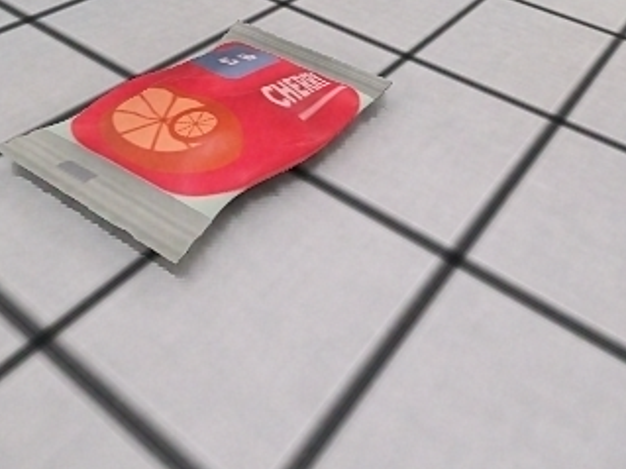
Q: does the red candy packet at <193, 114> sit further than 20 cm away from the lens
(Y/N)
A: N
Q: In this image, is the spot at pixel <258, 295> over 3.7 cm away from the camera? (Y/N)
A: Y
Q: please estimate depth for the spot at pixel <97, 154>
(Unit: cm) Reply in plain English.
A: Roughly 8.5 cm.
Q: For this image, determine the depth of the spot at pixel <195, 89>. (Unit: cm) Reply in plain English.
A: Roughly 9.2 cm.
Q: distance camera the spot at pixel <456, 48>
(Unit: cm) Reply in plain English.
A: It's 11.8 cm away.
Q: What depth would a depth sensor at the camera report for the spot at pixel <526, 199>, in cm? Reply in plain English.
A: The depth is 8.5 cm.
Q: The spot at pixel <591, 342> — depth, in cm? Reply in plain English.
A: The depth is 6.7 cm.
